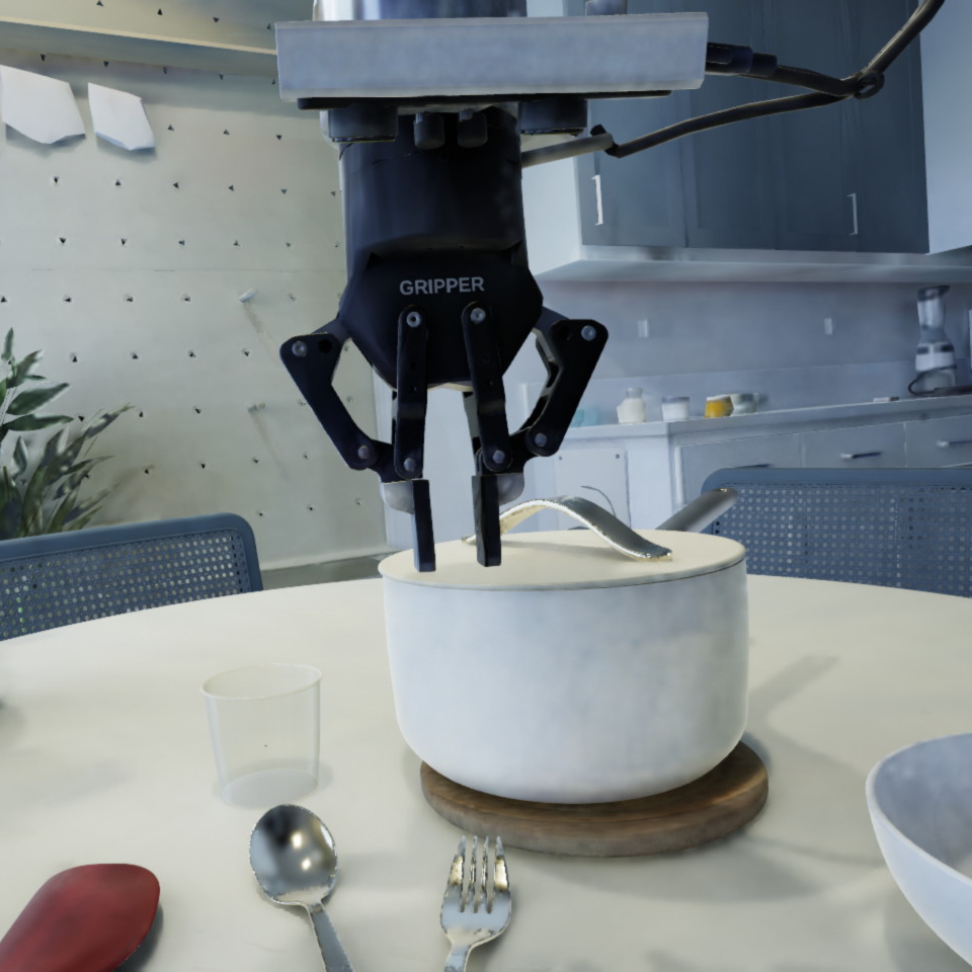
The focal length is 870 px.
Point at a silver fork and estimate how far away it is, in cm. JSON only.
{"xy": [464, 939], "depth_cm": 32.4}
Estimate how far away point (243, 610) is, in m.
1.042
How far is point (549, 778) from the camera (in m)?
0.406
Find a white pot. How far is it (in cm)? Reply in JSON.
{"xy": [608, 718], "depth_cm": 39.9}
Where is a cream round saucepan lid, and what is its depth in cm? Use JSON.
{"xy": [578, 563], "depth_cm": 43.9}
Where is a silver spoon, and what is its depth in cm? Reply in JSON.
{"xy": [285, 860], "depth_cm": 39.9}
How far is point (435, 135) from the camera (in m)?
0.312
